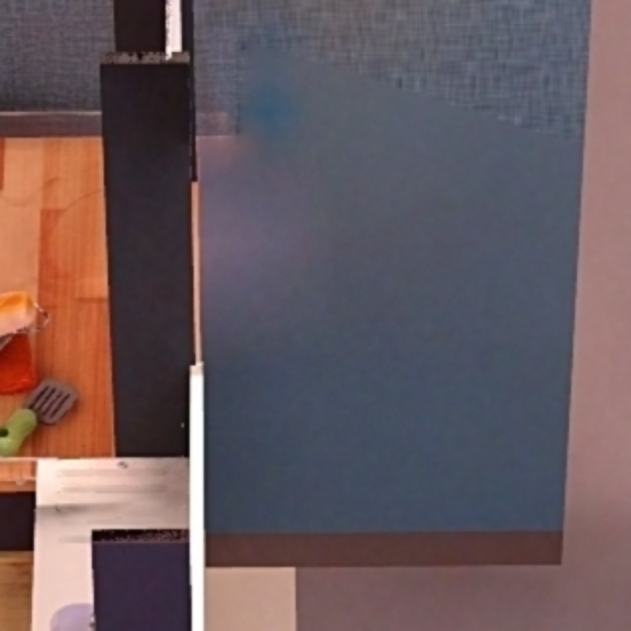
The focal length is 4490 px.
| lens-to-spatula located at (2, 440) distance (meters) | 3.28 |
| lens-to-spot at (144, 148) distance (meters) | 3.07 |
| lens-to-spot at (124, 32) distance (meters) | 3.42 |
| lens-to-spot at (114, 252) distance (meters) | 3.13 |
